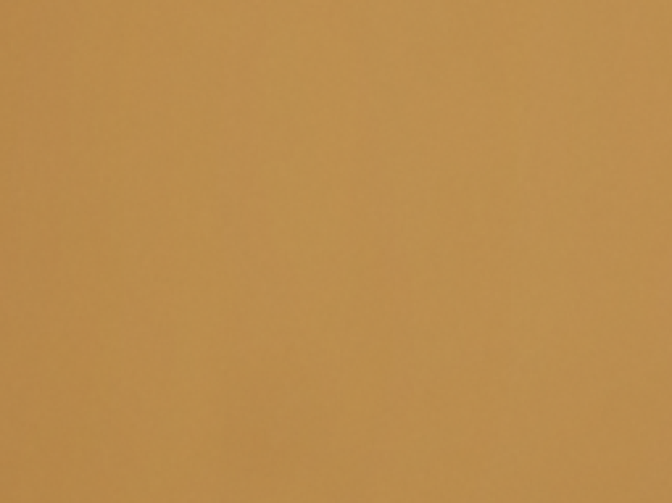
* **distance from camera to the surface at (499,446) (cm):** 20.7
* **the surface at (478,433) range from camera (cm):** 20.7
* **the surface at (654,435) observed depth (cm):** 20.9
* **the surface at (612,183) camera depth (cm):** 21.0
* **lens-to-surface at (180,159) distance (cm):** 20.4
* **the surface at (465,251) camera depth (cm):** 20.8
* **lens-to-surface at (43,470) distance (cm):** 20.1
